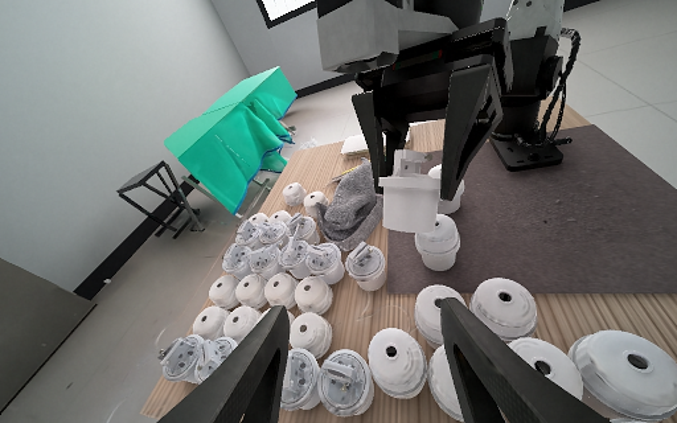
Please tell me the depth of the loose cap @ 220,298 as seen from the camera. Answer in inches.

13.7 inches

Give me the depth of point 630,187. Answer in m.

0.295 meters

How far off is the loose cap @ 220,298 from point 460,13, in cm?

40.7 centimeters

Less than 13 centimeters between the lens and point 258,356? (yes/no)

yes

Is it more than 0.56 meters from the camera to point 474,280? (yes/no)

no

